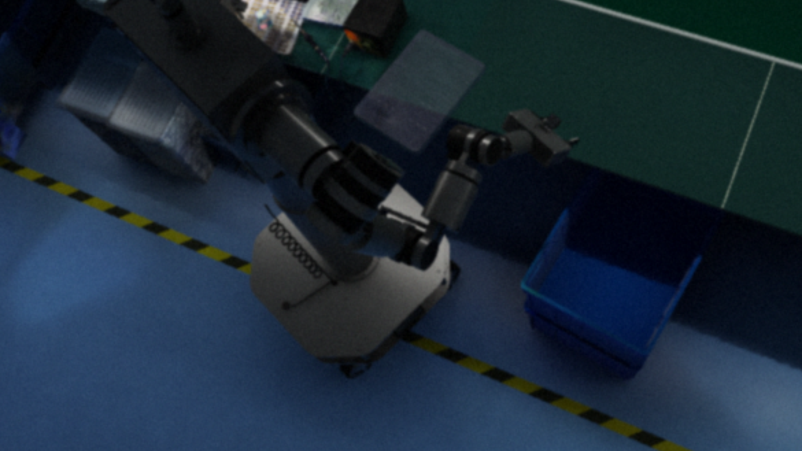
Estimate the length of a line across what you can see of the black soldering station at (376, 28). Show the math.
Actual size ≈ 15.1 cm
Edge pixels: (349, 14), (396, 39)
Apparent size = sqrt((396 - 349)^2 + (39 - 14)^2) = 53 px
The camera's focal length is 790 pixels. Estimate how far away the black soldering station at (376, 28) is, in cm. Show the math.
Depth = focal length * actual size / apparent size = 790 * 15.1 / 53 = 225.1 cm
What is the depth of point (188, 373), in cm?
289.4
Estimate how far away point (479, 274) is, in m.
2.896
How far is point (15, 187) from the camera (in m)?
3.259
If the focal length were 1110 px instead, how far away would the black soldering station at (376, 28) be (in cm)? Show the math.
Depth = focal length * actual size / apparent size = 1110 * 15.1 / 53 = 316.2 cm
